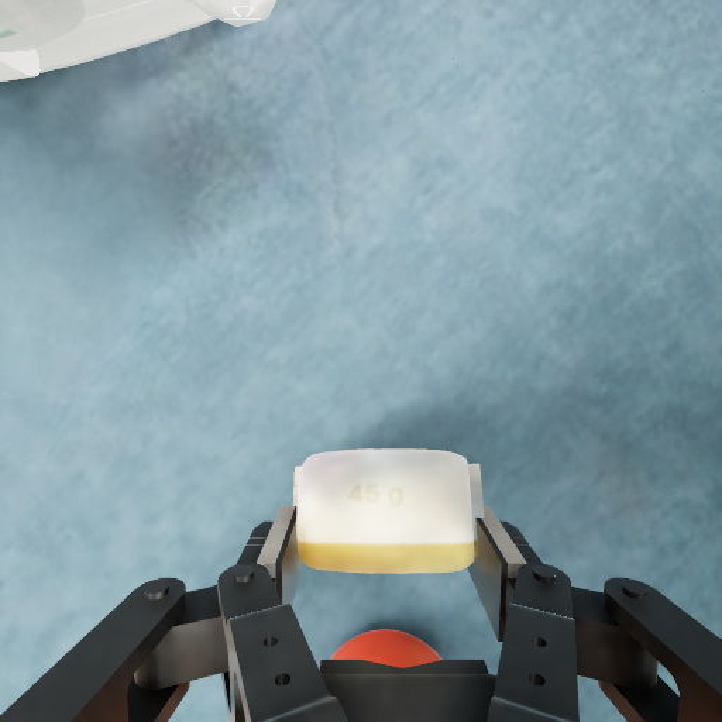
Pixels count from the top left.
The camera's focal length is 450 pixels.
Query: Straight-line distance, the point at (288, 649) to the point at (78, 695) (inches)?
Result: A string stretched from the point at (288, 649) to the point at (78, 695) would measure 1.4 inches.
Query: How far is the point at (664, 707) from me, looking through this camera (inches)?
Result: In this image, the depth of the point at (664, 707) is roughly 3.8 inches.
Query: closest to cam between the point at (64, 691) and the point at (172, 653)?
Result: For the point at (64, 691) versus the point at (172, 653), closer to the camera is the point at (64, 691).
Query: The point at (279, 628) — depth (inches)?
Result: The depth of the point at (279, 628) is 3.3 inches.
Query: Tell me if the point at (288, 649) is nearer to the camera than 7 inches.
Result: Yes
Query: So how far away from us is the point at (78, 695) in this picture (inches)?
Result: The distance from the camera to the point at (78, 695) is 3.0 inches.
